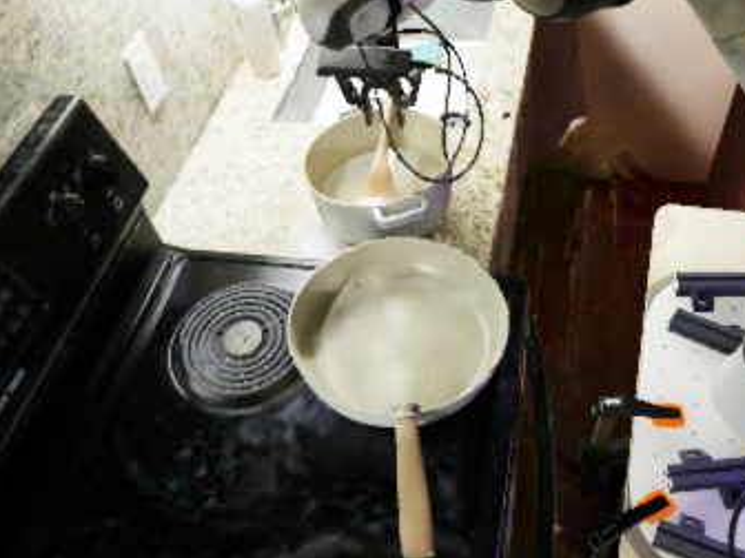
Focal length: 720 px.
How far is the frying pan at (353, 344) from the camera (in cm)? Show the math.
Physical size ≈ 21.9 cm
Edge pixels: (290, 355), (455, 411)
Apparent size = √((455 − 290)² + (411 − 355)²) = 174 px
Distance from the camera = focal length × physical size / apparent size = 720 × 21.9 / 174 = 90.6 cm
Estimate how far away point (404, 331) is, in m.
0.982
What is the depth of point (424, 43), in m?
1.778
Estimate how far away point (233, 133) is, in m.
1.423
